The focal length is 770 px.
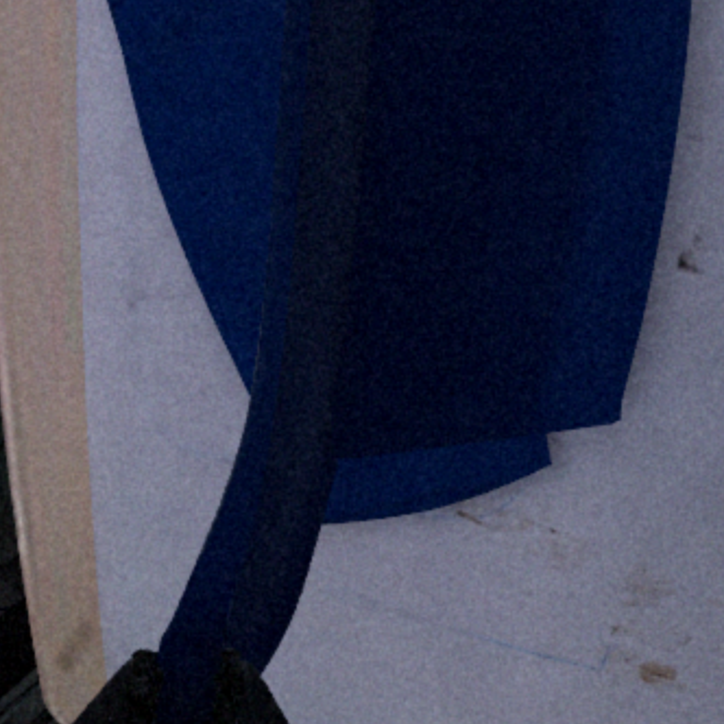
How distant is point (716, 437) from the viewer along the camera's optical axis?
25.2 cm

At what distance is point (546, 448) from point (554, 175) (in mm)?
104

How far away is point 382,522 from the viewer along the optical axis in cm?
31.3

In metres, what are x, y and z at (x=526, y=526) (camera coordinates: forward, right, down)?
(0.290, 0.065, 0.063)

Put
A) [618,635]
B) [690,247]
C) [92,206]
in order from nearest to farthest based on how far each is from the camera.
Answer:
[690,247]
[618,635]
[92,206]

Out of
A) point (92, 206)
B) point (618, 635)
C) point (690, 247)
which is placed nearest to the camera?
point (690, 247)

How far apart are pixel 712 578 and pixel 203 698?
247mm

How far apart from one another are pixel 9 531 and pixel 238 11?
57.97 inches

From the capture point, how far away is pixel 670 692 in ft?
0.944

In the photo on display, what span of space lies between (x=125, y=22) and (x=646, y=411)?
24.3 centimetres

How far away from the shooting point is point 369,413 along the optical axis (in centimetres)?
20.2

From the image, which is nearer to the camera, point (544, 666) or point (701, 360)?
point (701, 360)

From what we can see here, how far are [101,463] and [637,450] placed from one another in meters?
0.248

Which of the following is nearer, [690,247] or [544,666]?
[690,247]

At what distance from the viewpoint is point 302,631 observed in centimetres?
34.8

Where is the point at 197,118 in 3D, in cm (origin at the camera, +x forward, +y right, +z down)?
(27.7, -6.0, -9.3)

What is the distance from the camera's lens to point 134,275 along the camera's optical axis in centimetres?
31.8

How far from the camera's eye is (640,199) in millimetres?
221

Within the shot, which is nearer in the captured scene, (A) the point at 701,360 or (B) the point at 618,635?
(A) the point at 701,360

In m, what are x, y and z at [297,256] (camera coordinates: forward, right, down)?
(0.099, -0.008, -0.014)

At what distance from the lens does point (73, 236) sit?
34.7 centimetres

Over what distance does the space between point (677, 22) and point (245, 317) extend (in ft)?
0.625

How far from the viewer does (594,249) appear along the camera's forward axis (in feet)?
0.717
